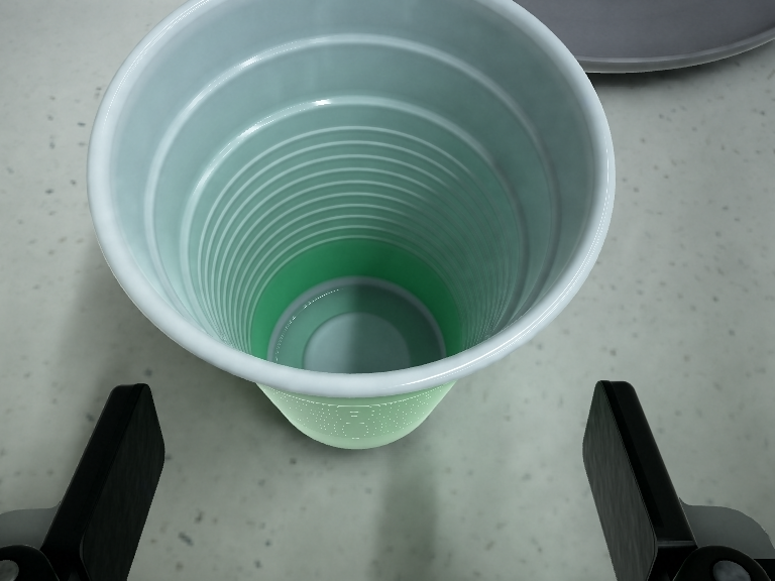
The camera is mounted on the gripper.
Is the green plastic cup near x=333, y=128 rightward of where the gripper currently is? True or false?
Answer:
False.
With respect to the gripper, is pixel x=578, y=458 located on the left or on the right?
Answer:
Right, as far as I can tell.
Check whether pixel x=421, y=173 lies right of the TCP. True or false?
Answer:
True.
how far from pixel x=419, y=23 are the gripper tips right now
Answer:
7.4 cm away.
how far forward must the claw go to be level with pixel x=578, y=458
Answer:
Around 3.6 cm forward.
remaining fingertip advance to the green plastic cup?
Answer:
5.3 cm from the fingertips.
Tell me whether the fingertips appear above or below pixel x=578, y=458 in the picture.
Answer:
The fingertips appear above pixel x=578, y=458 in the picture.
